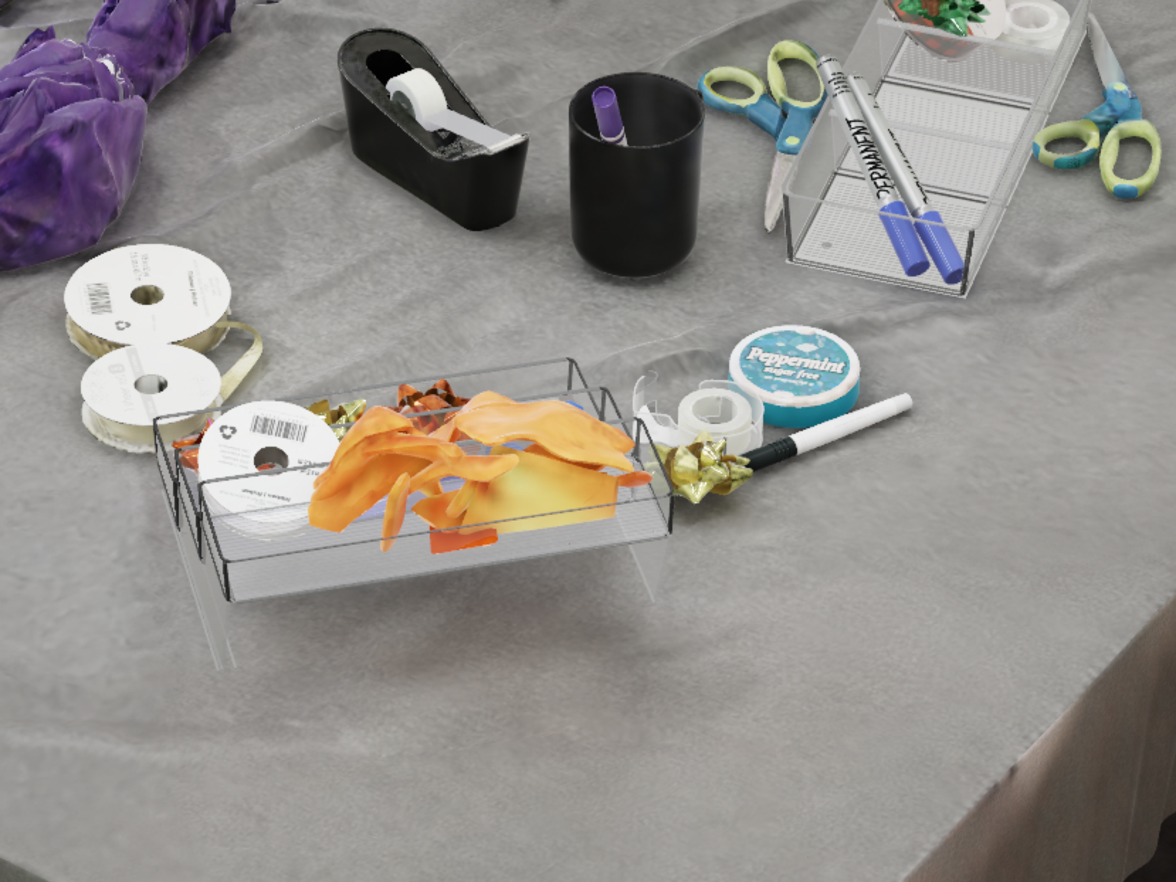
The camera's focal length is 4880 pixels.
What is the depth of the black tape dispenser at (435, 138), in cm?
321.9
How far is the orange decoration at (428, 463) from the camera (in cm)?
268.7
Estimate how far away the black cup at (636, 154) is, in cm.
302.3
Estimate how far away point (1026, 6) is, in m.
3.224
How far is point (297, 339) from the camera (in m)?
2.952
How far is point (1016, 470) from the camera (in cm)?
287.2
